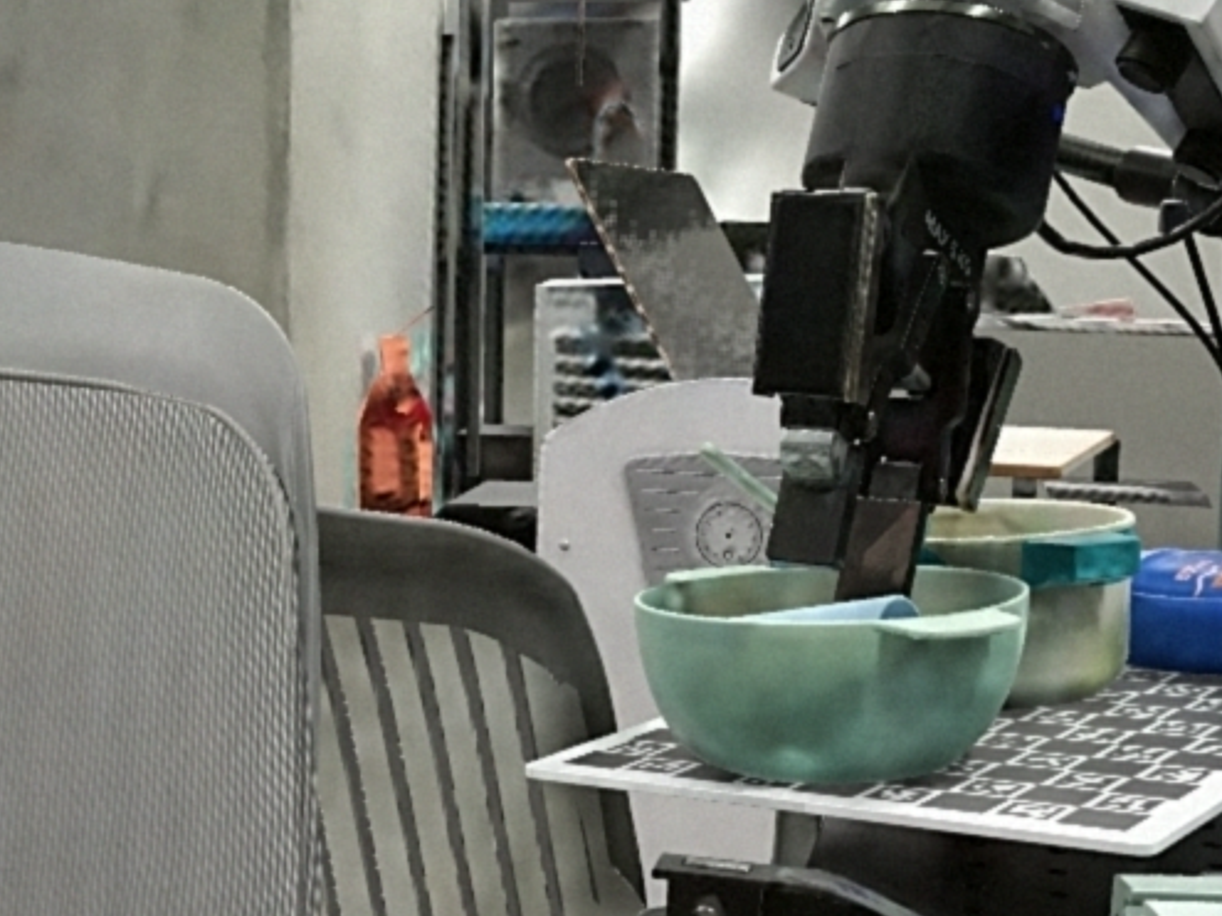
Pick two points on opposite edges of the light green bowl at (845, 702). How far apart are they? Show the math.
True span ≈ 10.8 cm
Opposite edges: (644, 675), (1014, 675)
Span in pixels = 1014 - 644 = 370 px
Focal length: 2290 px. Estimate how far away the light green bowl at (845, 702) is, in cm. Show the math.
Distance = focal length × true span / span in pixels = 2290 × 10.8 / 370 = 66.8 cm
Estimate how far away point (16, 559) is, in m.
0.576
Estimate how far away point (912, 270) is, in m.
0.686
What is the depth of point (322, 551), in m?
0.722
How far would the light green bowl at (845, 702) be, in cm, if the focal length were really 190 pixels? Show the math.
Distance = focal length × true span / span in pixels = 190 × 10.8 / 370 = 5.5 cm
